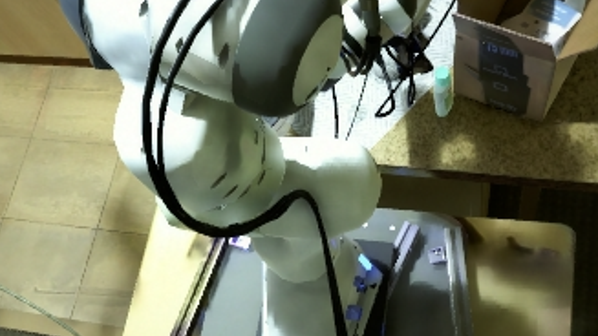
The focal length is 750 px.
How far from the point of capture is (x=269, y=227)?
0.80m

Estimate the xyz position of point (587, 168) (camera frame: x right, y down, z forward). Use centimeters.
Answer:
(46.0, 0.2, 120.5)

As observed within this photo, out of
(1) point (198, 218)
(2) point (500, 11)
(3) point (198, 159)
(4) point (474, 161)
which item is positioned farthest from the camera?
(2) point (500, 11)

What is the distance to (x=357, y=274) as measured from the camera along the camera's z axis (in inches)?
41.59

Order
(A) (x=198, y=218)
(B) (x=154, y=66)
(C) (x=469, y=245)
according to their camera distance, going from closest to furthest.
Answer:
1. (B) (x=154, y=66)
2. (A) (x=198, y=218)
3. (C) (x=469, y=245)

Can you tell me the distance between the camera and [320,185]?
77.1cm

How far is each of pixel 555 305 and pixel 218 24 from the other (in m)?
0.79

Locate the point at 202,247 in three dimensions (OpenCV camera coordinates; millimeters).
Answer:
(-163, 134, 1251)

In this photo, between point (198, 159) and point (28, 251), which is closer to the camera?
point (198, 159)

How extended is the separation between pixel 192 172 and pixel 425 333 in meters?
0.65

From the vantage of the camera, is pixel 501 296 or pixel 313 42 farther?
pixel 501 296

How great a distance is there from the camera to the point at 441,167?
1.26 meters

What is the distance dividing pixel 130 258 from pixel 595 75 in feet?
4.91

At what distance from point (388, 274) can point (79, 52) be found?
1708mm

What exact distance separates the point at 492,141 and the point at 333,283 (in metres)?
0.55

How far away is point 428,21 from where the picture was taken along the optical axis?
4.536 ft

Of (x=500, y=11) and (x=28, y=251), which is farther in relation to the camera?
(x=28, y=251)

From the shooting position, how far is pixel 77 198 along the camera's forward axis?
2419 millimetres

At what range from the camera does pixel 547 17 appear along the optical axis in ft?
4.14

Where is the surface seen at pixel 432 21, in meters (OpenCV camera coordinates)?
(0.242, -0.267, 1.381)

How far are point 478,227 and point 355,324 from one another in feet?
0.82

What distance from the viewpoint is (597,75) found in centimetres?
127.0

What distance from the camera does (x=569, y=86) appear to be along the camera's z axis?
1272 millimetres
